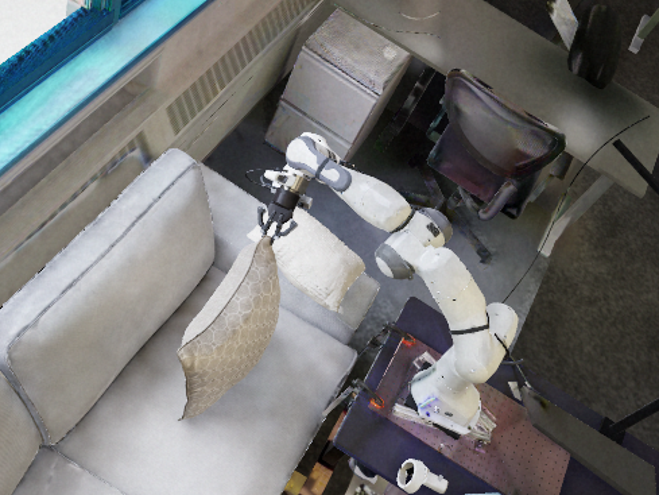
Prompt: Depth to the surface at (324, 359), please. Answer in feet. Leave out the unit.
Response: 8.9

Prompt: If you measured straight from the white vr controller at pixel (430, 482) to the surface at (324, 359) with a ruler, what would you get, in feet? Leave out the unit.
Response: 2.2

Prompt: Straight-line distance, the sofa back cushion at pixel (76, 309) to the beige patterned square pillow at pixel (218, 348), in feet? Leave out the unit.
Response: 1.3

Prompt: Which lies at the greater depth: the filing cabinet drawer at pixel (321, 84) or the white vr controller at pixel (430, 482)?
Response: filing cabinet drawer

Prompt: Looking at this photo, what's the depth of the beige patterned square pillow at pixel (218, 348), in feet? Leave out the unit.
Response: 6.9

